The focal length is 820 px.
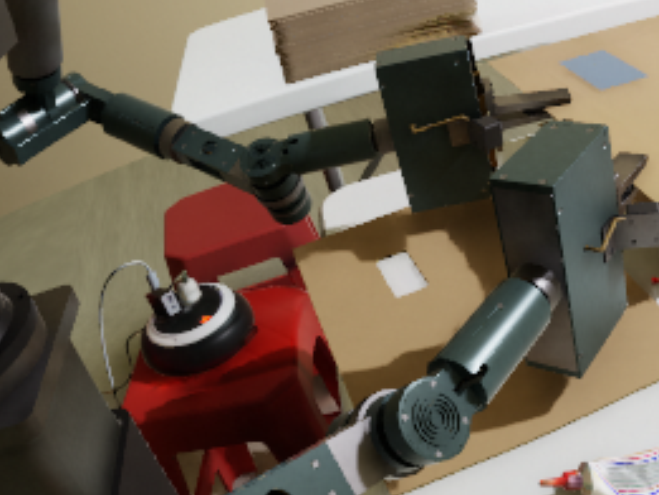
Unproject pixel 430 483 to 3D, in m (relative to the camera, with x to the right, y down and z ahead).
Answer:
(0.065, 0.157, 0.528)

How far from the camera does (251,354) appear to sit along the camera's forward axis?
122.3 centimetres

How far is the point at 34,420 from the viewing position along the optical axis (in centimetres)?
45.5

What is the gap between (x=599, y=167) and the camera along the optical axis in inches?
19.74

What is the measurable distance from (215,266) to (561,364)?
1.17m

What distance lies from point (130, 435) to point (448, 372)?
281 mm

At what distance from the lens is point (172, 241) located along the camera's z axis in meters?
1.70

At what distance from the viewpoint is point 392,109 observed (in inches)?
28.67

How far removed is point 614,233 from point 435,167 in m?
0.25

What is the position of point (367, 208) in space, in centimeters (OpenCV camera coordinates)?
(4.0, -4.2, 87.5)

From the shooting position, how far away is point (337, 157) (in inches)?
29.99

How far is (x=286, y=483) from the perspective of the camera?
411mm

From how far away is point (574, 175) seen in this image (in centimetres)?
47.5

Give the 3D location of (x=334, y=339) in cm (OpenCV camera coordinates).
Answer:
(0.4, 7.7, 69.1)

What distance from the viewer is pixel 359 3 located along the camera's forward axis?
1.20m
